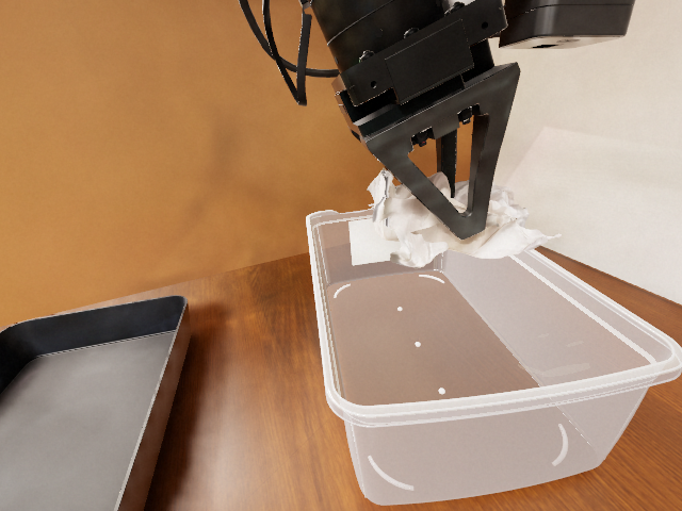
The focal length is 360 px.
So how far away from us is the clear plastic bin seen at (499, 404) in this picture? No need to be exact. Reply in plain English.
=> The depth of the clear plastic bin seen at (499, 404) is 16 cm.
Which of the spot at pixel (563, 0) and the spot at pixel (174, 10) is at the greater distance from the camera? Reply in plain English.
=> Given the spot at pixel (563, 0) and the spot at pixel (174, 10), the farther one from the lens is the spot at pixel (174, 10).
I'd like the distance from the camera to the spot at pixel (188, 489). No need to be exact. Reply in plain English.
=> The spot at pixel (188, 489) lies at roughly 24 cm from the camera.
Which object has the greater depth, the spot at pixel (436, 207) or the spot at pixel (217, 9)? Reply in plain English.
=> Between the spot at pixel (436, 207) and the spot at pixel (217, 9), the object deeper in the scene is the spot at pixel (217, 9).
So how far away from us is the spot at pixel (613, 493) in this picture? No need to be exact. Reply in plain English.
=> Measured from the camera, the spot at pixel (613, 493) is 22 cm away.
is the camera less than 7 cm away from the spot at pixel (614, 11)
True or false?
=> False.
